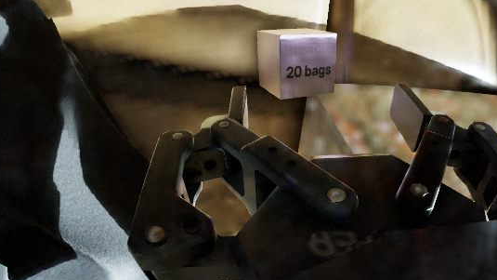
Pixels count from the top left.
**How much does the wrist need to advance for the fingertips to be even with the small pink box located at (299, 73)?**
74 mm

**Along the approach direction, how far is the point at (333, 127) past the fingertips?**
51 mm

**For alignment with the point at (333, 127), what lateral step should the arm take?**
28 mm to the right

